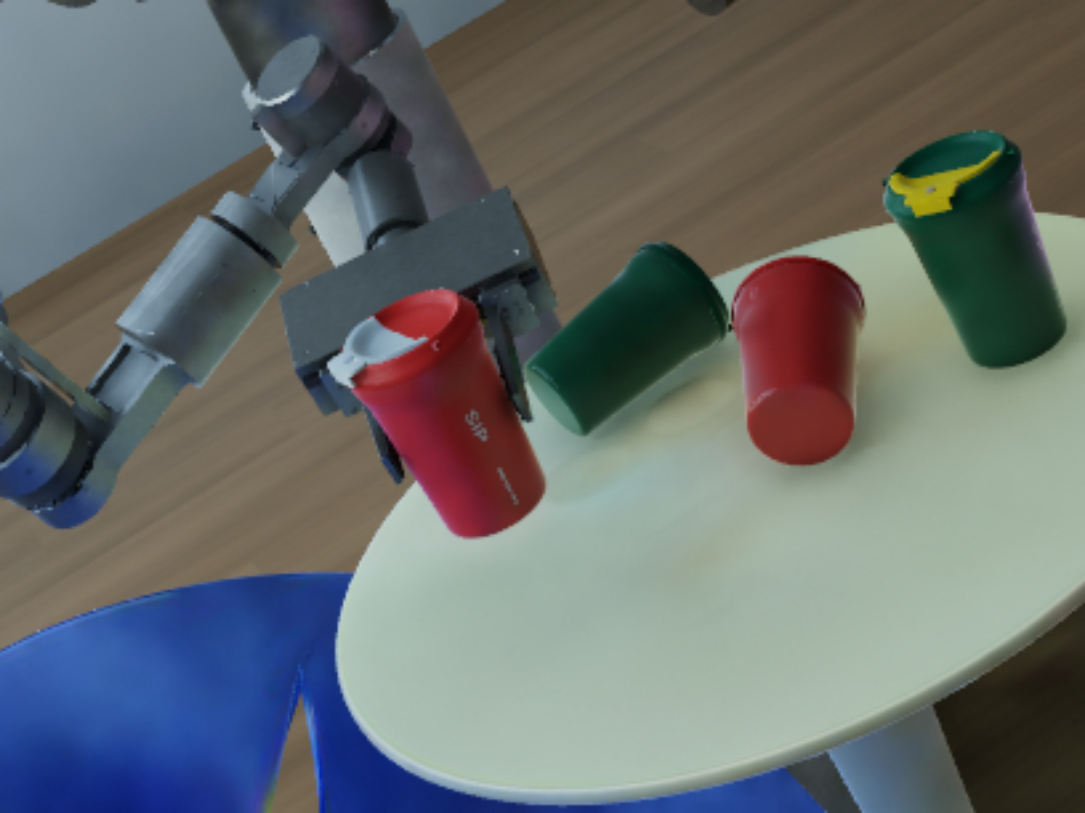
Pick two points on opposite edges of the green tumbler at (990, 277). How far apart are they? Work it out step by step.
Physical size ≈ 7.2 cm
Opposite edges: (939, 299), (1047, 254)
Apparent size = √((1047 - 939)² + (299 - 254)²) = 117 px
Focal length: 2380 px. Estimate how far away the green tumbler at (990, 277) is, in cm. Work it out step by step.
Depth = focal length × physical size / apparent size = 2380 × 7.2 / 117 = 146.5 cm
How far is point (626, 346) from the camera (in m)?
1.65
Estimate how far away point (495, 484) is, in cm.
140.0
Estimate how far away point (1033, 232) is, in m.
1.47
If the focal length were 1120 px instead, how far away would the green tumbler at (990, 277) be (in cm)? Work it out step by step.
Depth = focal length × physical size / apparent size = 1120 × 7.2 / 117 = 68.9 cm
